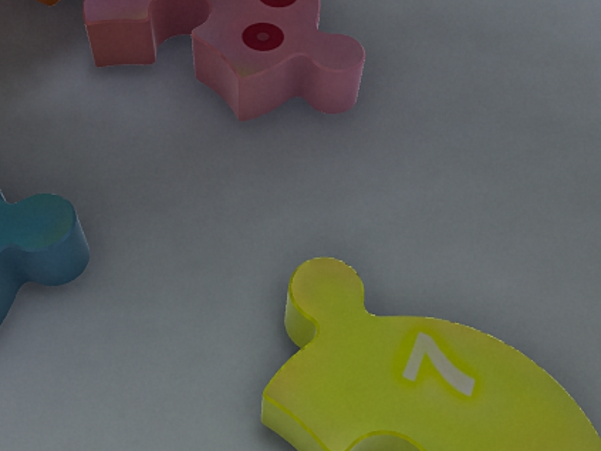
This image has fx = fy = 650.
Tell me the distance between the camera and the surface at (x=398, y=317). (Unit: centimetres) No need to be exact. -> 10 centimetres.
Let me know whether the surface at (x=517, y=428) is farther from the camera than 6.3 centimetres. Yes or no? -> Yes.
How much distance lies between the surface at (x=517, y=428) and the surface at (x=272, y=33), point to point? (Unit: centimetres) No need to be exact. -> 9 centimetres.
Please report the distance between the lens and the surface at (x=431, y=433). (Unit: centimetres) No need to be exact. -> 9 centimetres.
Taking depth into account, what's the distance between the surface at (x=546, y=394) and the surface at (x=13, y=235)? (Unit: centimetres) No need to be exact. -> 8 centimetres.
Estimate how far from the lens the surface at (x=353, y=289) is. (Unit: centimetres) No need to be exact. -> 10 centimetres.
